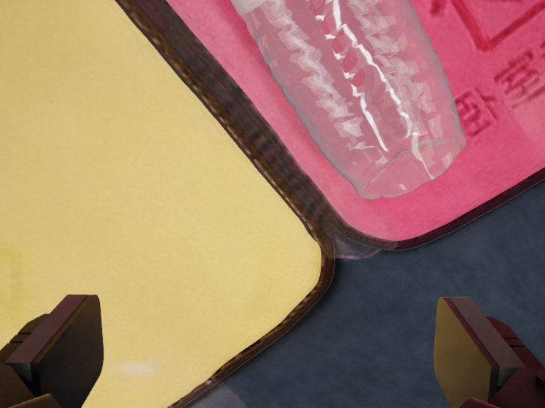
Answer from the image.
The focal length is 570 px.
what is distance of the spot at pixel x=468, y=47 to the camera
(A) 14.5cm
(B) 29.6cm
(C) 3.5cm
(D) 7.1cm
(B) 29.6cm
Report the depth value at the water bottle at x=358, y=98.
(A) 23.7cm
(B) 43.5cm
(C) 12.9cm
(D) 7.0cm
(A) 23.7cm
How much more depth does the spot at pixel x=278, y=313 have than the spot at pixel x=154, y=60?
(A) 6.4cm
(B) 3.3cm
(A) 6.4cm
